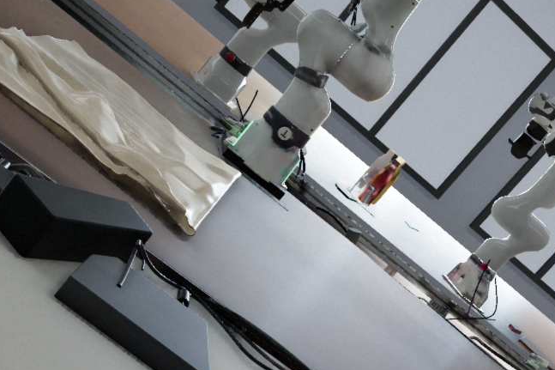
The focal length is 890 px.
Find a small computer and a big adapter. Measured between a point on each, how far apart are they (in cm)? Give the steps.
Small computer: pixel (157, 329), depth ≈ 89.4 cm
Big adapter: pixel (57, 211), depth ≈ 88.1 cm
Gap in the image plane ≈ 15.1 cm
Depth gap = 89.4 - 88.1 = 1.3 cm
Distance = sqrt(gap in the image plane^2 + depth gap^2) = sqrt(15.1^2 + 1.3^2) = 15.2 cm
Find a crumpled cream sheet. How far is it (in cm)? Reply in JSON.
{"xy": [173, 160], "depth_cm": 157.3}
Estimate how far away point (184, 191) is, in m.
1.491
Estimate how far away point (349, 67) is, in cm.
200.2
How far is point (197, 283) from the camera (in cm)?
116.1
